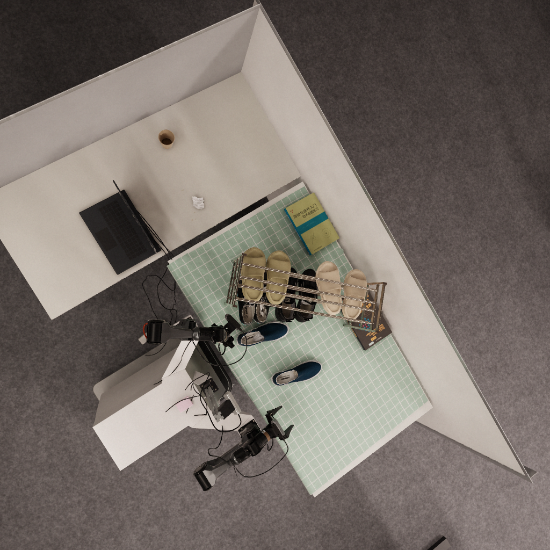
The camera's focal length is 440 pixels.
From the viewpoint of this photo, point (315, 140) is 6.6 ft away.
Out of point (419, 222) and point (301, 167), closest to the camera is point (301, 167).
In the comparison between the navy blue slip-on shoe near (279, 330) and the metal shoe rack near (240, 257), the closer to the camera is the metal shoe rack.
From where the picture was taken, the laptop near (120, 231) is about 6.9 ft away.
